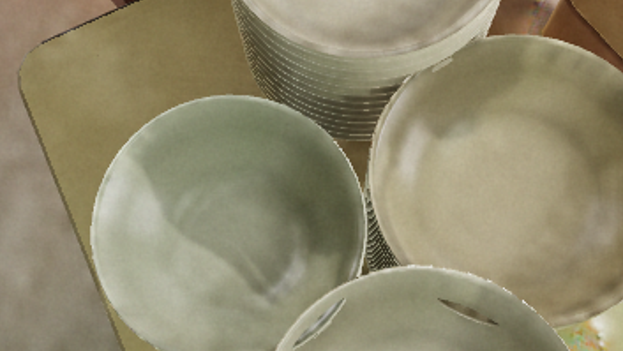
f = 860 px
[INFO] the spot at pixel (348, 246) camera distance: 46.2 centimeters
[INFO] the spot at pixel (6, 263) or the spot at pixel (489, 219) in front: The spot at pixel (489, 219)
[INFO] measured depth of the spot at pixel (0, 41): 126.3 centimeters
